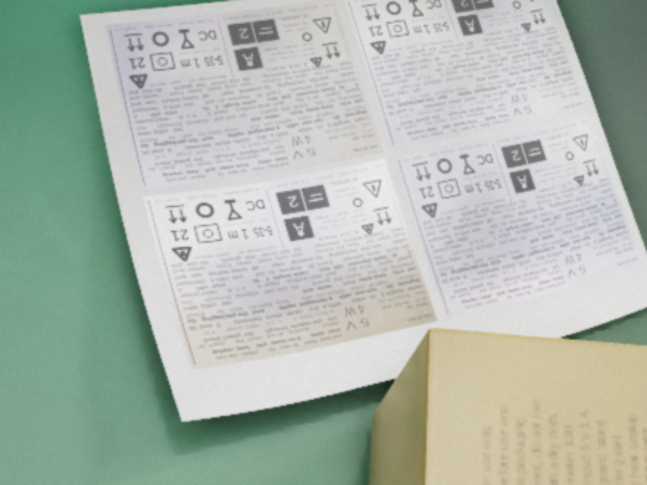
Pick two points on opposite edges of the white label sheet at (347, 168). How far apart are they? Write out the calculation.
Physical size ≈ 17.3 cm
Edges: (123, 225), (595, 107)
Size in the image = √((595 - 123)² + (225 - 107)²) = 487 px
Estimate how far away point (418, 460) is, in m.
0.29
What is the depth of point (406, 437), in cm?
30.7
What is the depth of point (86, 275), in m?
0.37
